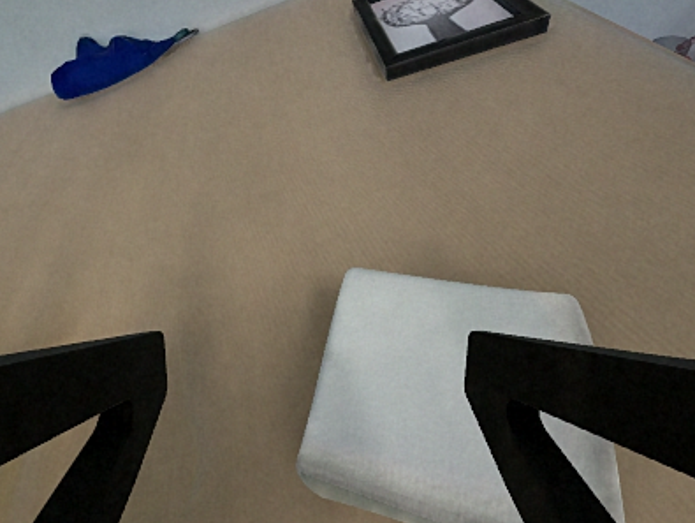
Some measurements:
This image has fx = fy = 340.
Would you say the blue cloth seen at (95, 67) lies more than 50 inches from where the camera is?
No
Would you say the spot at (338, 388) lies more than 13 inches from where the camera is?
No
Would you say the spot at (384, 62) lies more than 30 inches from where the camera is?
No
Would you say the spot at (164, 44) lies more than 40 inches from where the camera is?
No
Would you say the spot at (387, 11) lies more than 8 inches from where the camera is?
Yes
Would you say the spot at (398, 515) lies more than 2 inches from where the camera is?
Yes
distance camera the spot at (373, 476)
About 5.3 inches
